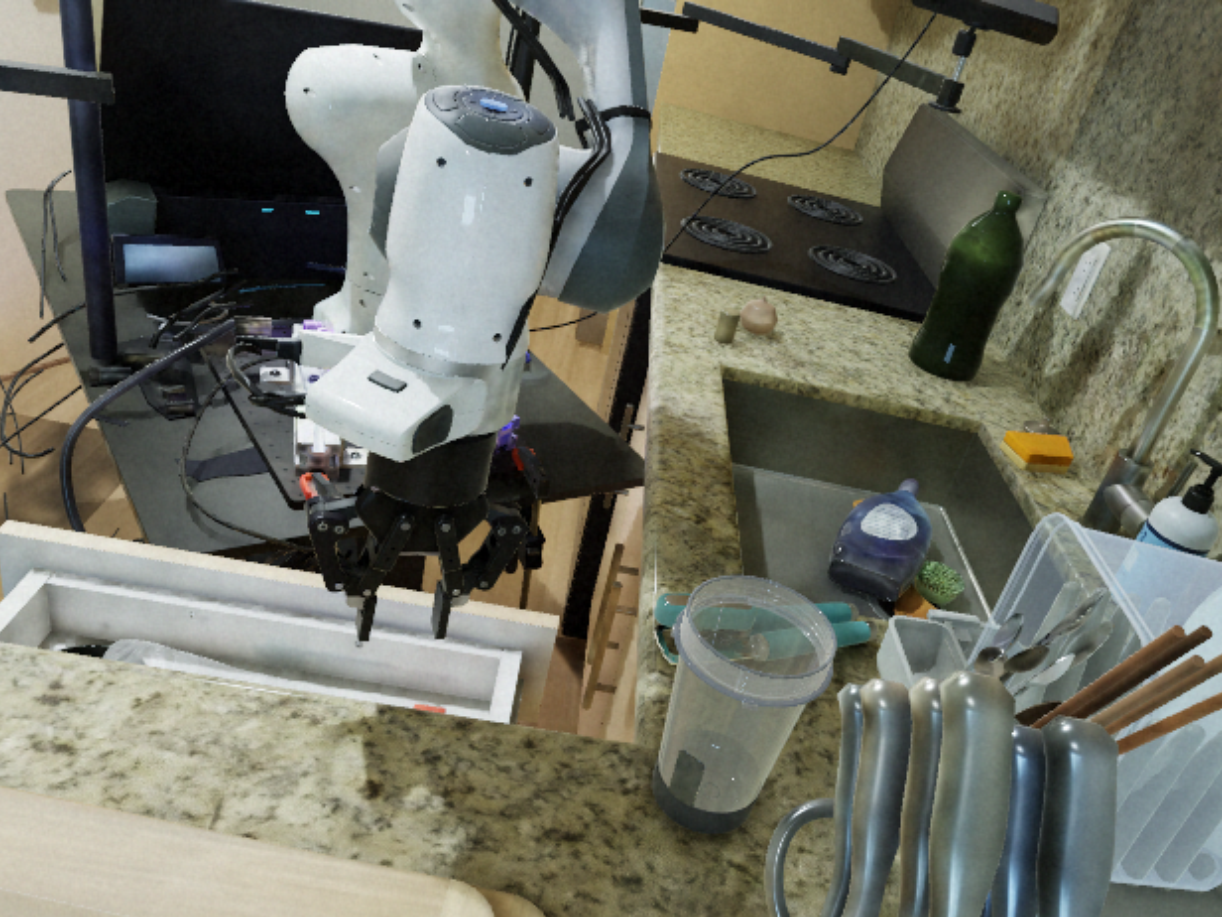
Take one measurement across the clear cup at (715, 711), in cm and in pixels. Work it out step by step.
Real size ≈ 17.2 cm
Opposite edges: (658, 805), (790, 589)
Size in pixels = √((790 − 658)² + (805 − 589)²) = 253 px
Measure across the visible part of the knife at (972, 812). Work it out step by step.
Real size ≈ 2.5 cm
Opposite edges: (932, 810), (1007, 815)
Size in pixels = √((1007 − 932)² + (815 − 810)²) = 75 px
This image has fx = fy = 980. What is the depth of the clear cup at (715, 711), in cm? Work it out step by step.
Distance = focal length × real size / size in pixels = 980 × 17.2 / 253 = 66.6 cm
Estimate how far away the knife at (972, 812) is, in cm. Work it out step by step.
Distance = focal length × real size / size in pixels = 980 × 2.5 / 75 = 32.7 cm
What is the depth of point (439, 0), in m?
0.906
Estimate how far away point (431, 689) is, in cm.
88.2
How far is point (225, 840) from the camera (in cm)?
53.8
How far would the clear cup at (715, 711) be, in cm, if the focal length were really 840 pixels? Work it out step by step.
Distance = focal length × real size / size in pixels = 840 × 17.2 / 253 = 57.1 cm
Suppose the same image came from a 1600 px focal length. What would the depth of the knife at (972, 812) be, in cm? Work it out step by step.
Distance = focal length × real size / size in pixels = 1600 × 2.5 / 75 = 53.3 cm
